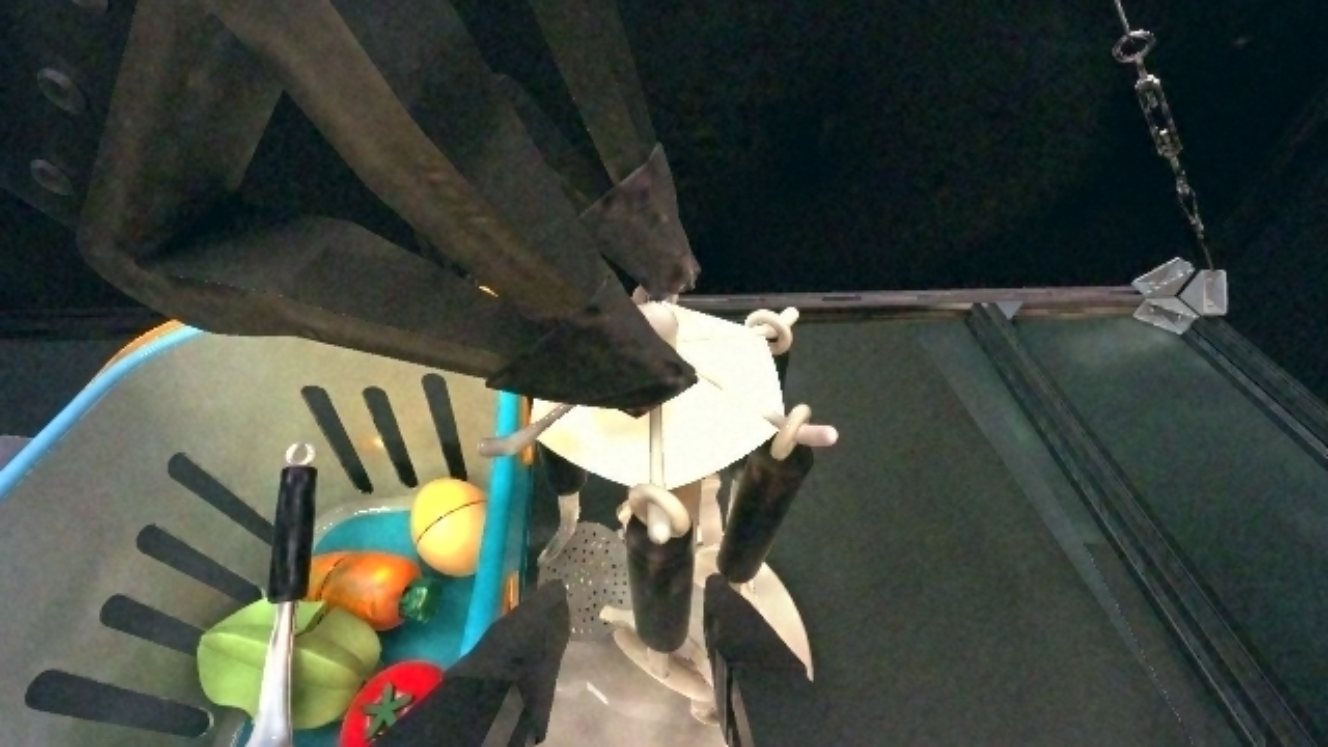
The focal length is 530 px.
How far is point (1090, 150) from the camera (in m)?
0.372
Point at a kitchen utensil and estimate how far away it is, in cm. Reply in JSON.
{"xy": [667, 662], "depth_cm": 15.7}
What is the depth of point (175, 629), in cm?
27.3
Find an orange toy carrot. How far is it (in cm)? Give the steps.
Position in the image: (360, 582)
Edges: (327, 575), (437, 608)
Span in pixels = sqrt((437 - 327)**2 + (608 - 575)**2) = 115 px
Physical span ~ 5.4 cm
Distance from the camera = focal length * physical span / span in pixels = 530 * 5.4 / 115 = 24.9 cm
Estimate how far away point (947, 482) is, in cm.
33.2
